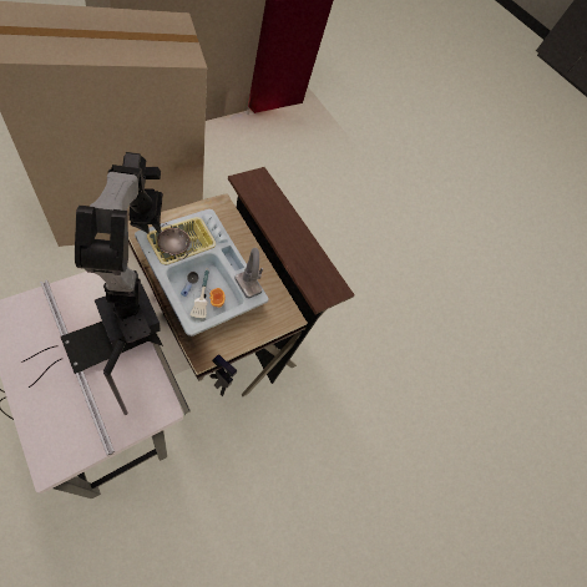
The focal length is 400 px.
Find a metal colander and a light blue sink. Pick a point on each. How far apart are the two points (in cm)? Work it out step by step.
Metal colander: at (178, 243), depth ≈ 128.9 cm
Light blue sink: at (224, 256), depth ≈ 127.8 cm
Difference in the image plane ≈ 15.4 cm
Depth difference = 128.9 - 127.8 = 1.1 cm
Total distance = √(difference in the image plane² + depth difference²) = √(15.4² + 1.1²) = 15.4 cm
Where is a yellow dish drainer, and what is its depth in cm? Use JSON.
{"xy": [203, 237], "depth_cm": 128.9}
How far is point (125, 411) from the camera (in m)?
1.081
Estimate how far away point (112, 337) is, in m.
1.117
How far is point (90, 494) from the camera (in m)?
1.466
